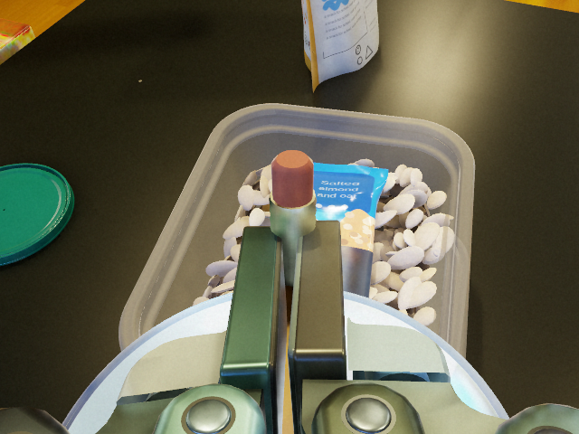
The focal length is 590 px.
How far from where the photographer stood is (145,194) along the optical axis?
40.8 cm

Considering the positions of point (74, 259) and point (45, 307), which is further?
point (74, 259)

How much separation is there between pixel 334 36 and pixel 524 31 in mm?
186

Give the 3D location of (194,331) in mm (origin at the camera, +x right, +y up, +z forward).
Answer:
(-23, -27, 142)

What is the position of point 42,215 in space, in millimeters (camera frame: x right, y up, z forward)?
(-163, 1, 392)

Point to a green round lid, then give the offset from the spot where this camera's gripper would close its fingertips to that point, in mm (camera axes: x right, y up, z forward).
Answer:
[33,225], offset (-167, 5, 279)

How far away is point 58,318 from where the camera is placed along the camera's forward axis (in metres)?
0.345

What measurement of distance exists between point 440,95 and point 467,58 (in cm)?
5.8

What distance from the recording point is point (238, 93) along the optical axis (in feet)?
1.570

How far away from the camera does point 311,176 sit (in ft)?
0.298

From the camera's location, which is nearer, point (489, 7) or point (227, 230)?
point (227, 230)

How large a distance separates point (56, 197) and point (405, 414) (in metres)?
0.383

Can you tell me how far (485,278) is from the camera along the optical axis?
346 mm

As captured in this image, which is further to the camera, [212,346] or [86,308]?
[86,308]

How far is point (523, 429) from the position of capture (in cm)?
5.8

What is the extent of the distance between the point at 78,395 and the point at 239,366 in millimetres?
274

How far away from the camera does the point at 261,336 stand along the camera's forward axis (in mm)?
75

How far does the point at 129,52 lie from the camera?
527 mm
